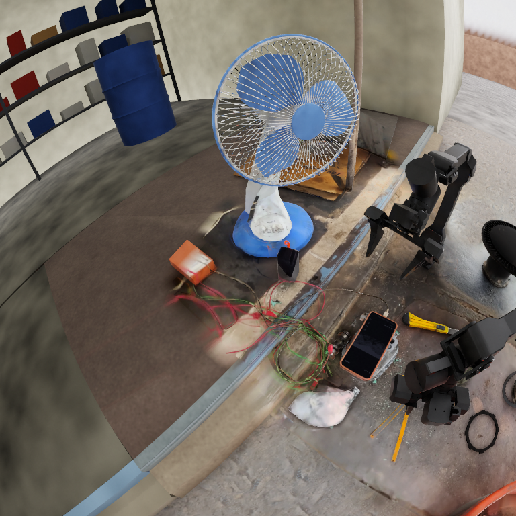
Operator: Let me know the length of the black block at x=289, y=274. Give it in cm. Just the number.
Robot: 11.2
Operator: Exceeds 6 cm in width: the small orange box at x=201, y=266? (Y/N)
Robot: Y
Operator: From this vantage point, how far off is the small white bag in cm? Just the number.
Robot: 53.8
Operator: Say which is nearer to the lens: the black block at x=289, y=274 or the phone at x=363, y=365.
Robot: phone
